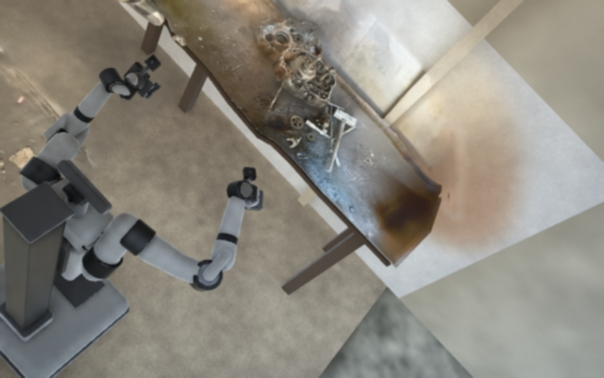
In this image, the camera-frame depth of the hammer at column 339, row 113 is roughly 2.33 m.
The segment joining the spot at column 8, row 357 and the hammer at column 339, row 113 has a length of 1.64 m.
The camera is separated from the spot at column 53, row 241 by 1.40 m.
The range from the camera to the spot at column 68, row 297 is 2.19 m.
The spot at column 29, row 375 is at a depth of 2.03 m.
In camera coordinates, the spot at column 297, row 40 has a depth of 2.40 m.
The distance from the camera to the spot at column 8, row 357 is 2.04 m.
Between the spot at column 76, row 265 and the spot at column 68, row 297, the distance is 0.63 m.
